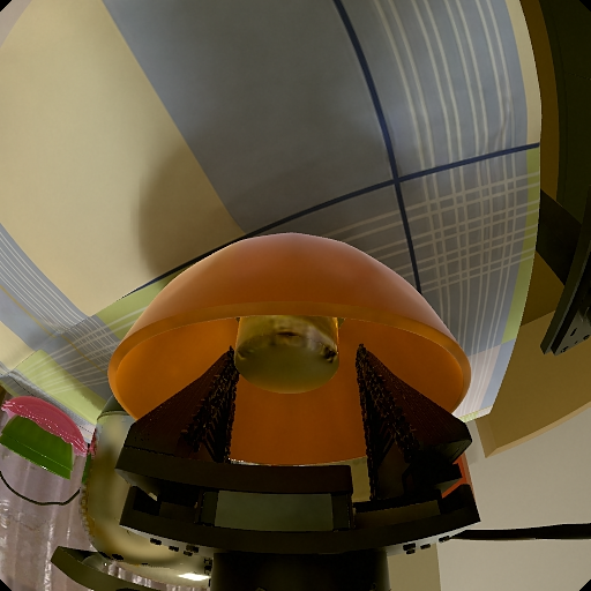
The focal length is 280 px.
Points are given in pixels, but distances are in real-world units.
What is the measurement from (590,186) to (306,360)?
8.43 inches

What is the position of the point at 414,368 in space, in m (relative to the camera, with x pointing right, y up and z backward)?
(0.062, -0.038, -0.135)

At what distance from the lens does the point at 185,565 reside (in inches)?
5.36

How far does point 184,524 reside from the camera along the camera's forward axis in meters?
0.051

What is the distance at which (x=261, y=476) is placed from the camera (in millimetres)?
64

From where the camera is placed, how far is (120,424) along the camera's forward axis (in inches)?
8.16

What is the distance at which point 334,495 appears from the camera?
0.062 meters

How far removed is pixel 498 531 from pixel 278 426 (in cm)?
14.7

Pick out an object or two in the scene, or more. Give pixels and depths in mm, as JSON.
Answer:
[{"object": "pink plate", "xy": [66, 424], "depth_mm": 321}, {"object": "green bowl", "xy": [52, 465], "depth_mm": 265}]

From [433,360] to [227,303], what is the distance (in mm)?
101

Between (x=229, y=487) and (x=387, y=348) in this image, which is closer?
(x=229, y=487)

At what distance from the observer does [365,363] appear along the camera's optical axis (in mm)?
131

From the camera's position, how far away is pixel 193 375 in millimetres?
154

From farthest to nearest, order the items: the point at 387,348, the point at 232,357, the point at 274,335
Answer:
1. the point at 387,348
2. the point at 232,357
3. the point at 274,335

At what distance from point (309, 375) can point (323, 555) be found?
85 millimetres

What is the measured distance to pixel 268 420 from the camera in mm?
173

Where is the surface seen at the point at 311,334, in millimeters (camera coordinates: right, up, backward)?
(6, -16, -116)

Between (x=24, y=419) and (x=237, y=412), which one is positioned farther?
(x=24, y=419)
